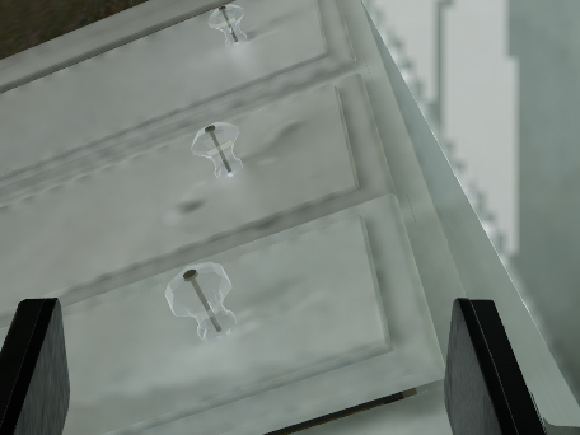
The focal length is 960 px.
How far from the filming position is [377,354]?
41.3 centimetres

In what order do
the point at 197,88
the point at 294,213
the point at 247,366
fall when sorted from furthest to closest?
the point at 197,88
the point at 294,213
the point at 247,366

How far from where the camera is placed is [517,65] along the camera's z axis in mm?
101

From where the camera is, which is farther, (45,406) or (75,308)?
(75,308)

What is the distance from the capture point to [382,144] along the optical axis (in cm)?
62.2

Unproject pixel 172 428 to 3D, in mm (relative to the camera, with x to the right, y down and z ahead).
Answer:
(-52, 93, 424)

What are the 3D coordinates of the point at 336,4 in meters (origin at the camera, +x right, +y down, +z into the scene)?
(0.042, -0.191, 0.856)

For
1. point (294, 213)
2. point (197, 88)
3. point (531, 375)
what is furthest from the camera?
point (197, 88)

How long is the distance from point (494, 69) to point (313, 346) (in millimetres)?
336

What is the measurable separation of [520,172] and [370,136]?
0.511 meters

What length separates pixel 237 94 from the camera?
30.01 inches

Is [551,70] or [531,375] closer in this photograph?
[551,70]

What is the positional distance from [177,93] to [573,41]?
721 mm

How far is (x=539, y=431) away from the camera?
125 mm

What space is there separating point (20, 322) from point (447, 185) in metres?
0.433

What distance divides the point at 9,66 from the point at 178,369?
29.16 inches

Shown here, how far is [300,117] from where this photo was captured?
0.670 meters

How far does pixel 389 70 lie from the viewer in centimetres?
71.8

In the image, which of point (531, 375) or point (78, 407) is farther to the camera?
point (78, 407)

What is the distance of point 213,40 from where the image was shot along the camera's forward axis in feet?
2.917

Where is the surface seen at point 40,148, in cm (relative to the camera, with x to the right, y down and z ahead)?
(-21.6, -6.0, 82.0)

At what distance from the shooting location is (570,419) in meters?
0.379
